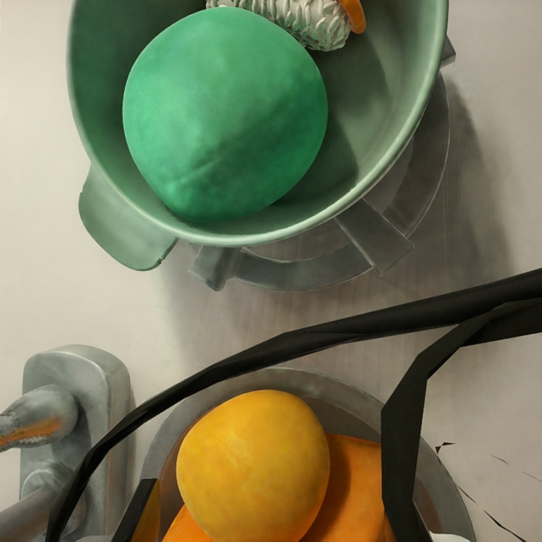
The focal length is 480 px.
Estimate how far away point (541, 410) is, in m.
0.189
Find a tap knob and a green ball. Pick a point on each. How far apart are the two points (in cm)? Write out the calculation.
Tap knob: pixel (44, 420), depth ~ 22.3 cm
Green ball: pixel (253, 94), depth ~ 13.2 cm
Gap in the image plane ~ 15.3 cm
Depth gap = 22.3 - 13.2 = 9.1 cm
Distance = sqrt(gap in the image plane**2 + depth gap**2) = sqrt(15.3**2 + 9.1**2) = 17.8 cm
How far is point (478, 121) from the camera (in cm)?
19.1
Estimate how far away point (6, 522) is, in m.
0.217
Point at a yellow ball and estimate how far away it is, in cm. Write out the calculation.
Location: (230, 491)
Edges: (176, 465), (330, 465)
Span in pixels = 330 - 176 = 154 px
Real span ~ 6.3 cm
Distance = focal length * real span / span in pixels = 480 * 6.3 / 154 = 19.6 cm
